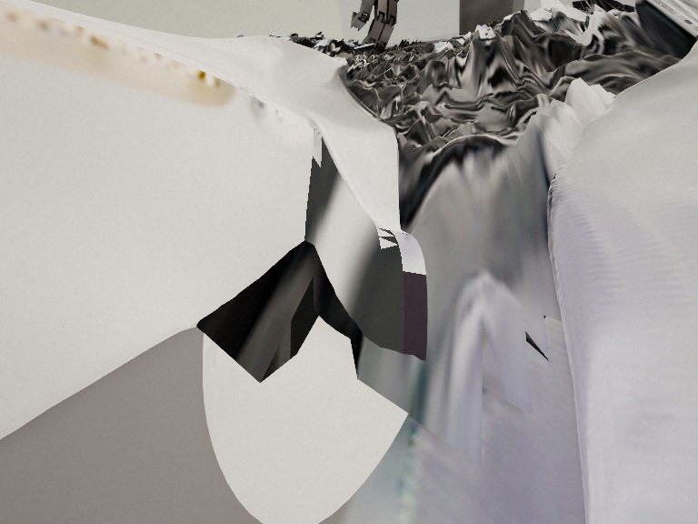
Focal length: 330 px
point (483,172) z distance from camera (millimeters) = 180
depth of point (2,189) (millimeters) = 96
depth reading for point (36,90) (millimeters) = 98
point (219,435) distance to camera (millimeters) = 104
